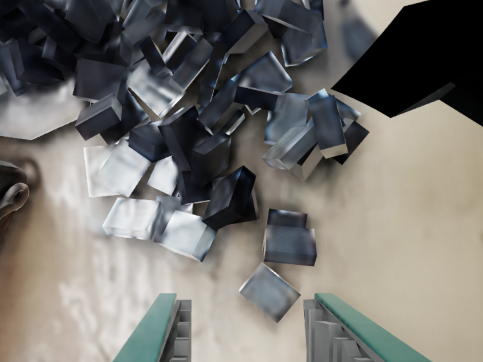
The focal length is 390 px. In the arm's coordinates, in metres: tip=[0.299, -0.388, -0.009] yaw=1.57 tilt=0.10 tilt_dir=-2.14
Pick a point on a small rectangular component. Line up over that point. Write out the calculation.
Small rectangular component: at (272, 291)
Where the gripper would land: (244, 319)
Gap right in the image ≈ 0.008 m
Gap up in the image ≈ 0.009 m
Image right, in the arm's axes = (cos(yaw), sin(yaw)) = (cos(1.57), sin(1.57)) = (0.001, 1.000)
Image up, in the arm's axes = (-sin(yaw), cos(yaw)) = (-1.000, 0.001)
Move = gap right × image right + gap up × image up = 0.008 × (0.001, 1.000) + 0.009 × (-1.000, 0.001) = (-0.009, 0.008) m
Target = tip + move = (0.299, -0.388) + (-0.009, 0.008) = (0.290, -0.380) m
Distance to move = √((-0.009)² + 0.008²) = 0.012 m
Lined up before moving (within 0.02 m)? 0.012 < 0.02, so yes
